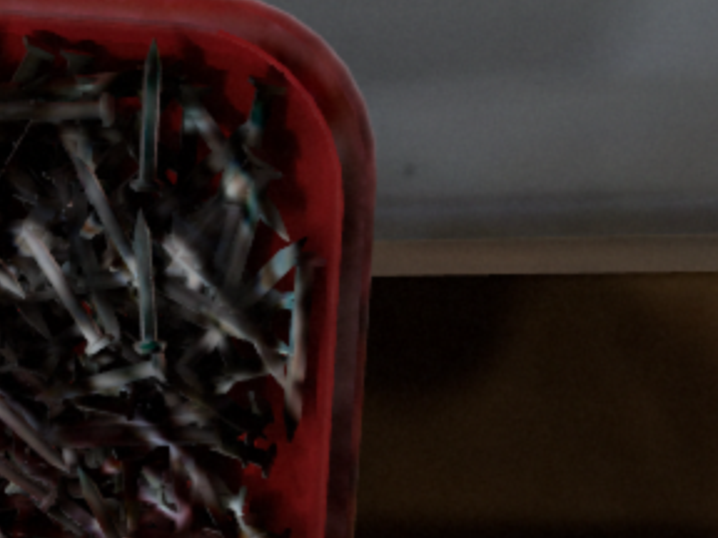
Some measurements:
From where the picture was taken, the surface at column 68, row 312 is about 4 inches away.
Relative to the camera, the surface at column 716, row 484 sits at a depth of 6 inches.
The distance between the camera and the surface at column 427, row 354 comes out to 6 inches.
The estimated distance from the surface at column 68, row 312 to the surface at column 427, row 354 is 3 inches.
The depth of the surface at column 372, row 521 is 7 inches.
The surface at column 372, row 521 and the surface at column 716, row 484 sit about 2 inches from each other.
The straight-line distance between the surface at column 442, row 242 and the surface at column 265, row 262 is 3 inches.
